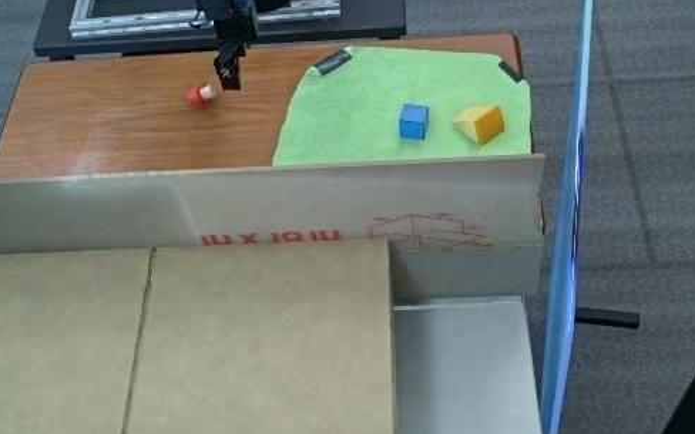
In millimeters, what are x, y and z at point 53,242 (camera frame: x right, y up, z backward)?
(-311, -27, -1083)

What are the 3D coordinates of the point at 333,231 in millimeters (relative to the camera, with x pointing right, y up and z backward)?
(-14, -15, -1064)

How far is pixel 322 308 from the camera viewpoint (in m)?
1.025

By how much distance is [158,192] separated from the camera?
0.999 meters

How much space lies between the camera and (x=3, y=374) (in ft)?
3.291

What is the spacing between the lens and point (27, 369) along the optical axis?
3.298 feet

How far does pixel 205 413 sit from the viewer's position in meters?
0.958

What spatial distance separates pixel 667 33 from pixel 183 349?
1675mm

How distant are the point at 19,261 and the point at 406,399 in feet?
1.447

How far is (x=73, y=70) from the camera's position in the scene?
1326 millimetres

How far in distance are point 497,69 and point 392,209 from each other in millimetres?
322

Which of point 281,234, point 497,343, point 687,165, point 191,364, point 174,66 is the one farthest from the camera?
point 687,165

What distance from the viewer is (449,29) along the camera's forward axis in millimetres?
2388

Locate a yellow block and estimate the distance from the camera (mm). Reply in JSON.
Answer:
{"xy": [484, 117], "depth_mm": 1165}

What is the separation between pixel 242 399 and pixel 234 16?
1.405 feet

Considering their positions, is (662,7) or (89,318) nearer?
(89,318)

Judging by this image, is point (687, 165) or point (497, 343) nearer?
point (497, 343)

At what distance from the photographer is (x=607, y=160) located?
209.0 cm

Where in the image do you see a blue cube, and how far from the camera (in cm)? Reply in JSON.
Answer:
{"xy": [412, 124], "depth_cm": 117.8}
